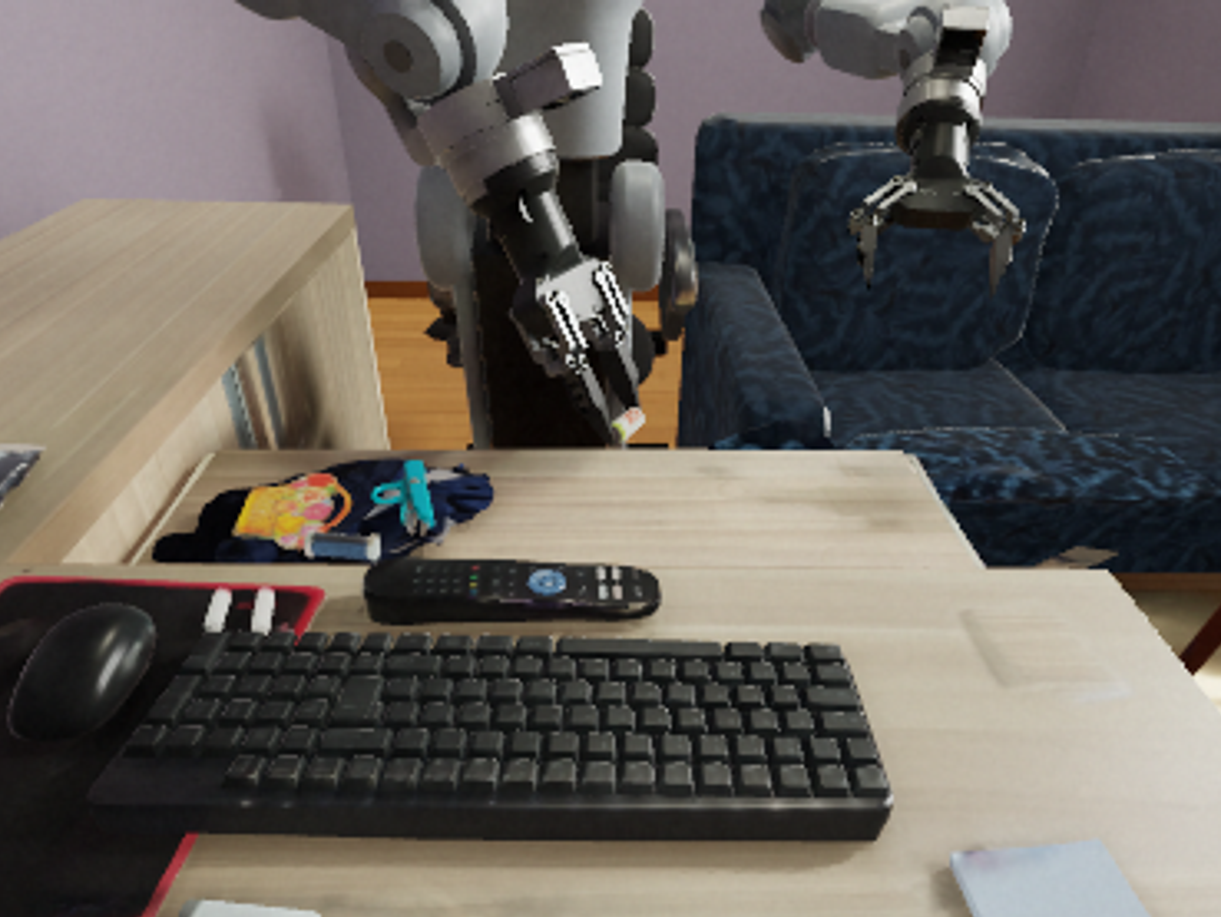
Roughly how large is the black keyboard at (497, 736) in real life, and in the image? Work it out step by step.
True size ≈ 37.8 cm
Endpoints: (129, 736), (872, 736)
Size in the image = 872 − 129 = 743 px
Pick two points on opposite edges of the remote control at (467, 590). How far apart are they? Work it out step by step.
True size ≈ 18.9 cm
Endpoints: (361, 590), (660, 590)
Size in the image = 660 − 361 = 299 px
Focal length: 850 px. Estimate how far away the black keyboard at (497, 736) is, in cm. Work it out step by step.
Distance from the camera = focal length × true size ÷ size in the image = 850 × 37.8 ÷ 743 = 43.2 cm
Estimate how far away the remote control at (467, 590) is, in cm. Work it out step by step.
Distance from the camera = focal length × true size ÷ size in the image = 850 × 18.9 ÷ 299 = 53.7 cm
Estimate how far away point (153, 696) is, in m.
0.478
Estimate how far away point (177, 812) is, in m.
0.398
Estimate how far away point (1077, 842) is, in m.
0.409
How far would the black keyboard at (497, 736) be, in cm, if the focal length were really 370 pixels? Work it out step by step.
Distance from the camera = focal length × true size ÷ size in the image = 370 × 37.8 ÷ 743 = 18.8 cm
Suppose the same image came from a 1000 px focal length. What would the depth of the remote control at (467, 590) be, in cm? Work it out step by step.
Distance from the camera = focal length × true size ÷ size in the image = 1000 × 18.9 ÷ 299 = 63.2 cm
